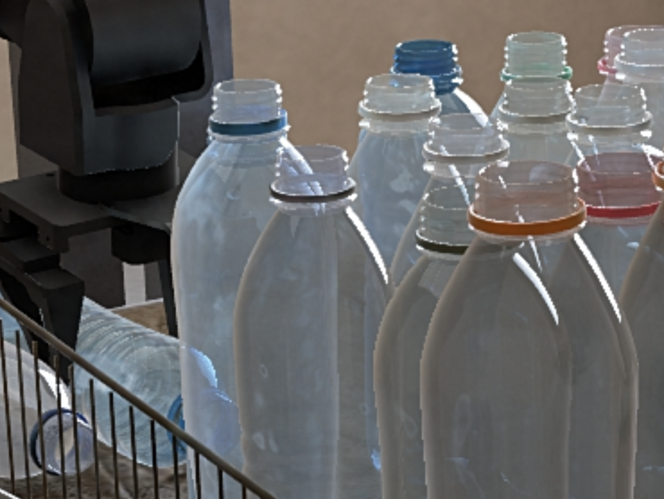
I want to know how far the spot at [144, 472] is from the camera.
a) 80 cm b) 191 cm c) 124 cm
c
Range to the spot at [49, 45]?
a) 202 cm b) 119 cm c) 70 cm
b
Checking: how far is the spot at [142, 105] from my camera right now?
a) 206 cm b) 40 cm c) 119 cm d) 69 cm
c
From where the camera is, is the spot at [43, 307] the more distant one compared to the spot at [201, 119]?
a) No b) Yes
a
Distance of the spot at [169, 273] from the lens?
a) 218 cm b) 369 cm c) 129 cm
c
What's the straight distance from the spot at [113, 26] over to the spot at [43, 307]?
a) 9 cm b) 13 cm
b
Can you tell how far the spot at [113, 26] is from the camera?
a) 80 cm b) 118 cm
b
